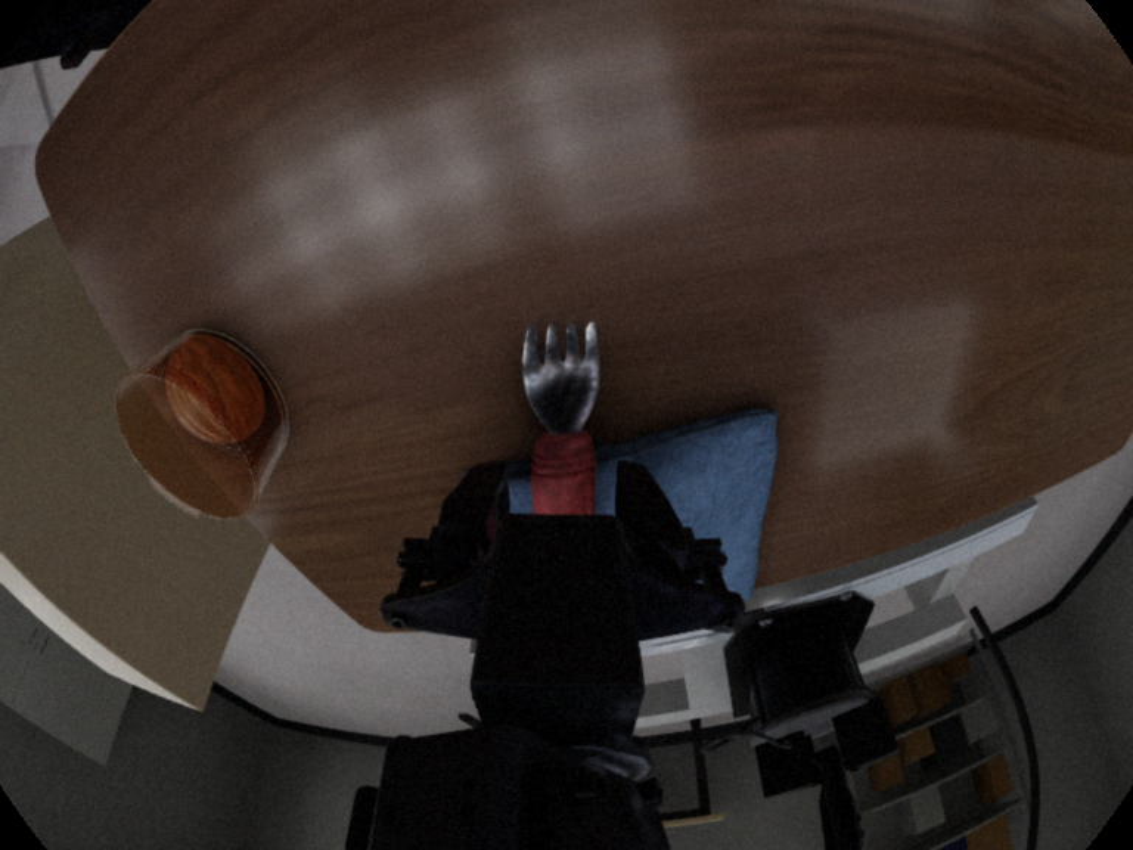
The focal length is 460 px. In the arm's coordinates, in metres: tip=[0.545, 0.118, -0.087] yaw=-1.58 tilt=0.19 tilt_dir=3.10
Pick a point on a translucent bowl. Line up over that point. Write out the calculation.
Translucent bowl: at (223, 481)
Going straight down, the gripper lands at: (562, 478)
Error right in the picture ≈ -0.173 m
Error up in the picture ≈ -0.015 m
Picture right, in the arm's axes = (cos(yaw), sin(yaw)) = (cos(-1.58), sin(-1.58)) = (-0.009, -1.000)
Picture up, in the arm's axes = (-sin(yaw), cos(yaw)) = (1.000, -0.009)
Move = error right · picture right + error up · picture up = -0.173 · (-0.009, -1.000) + (-0.015) · (1.000, -0.009) = (-0.013, 0.173) m
Goal = tip + move = (0.545, 0.118) + (-0.013, 0.173) = (0.532, 0.291) m
Length of the move = √((-0.013)² + 0.173²) = 0.173 m
Lined up before moving (within 0.02 m)? 0.173 ≥ 0.02, so no
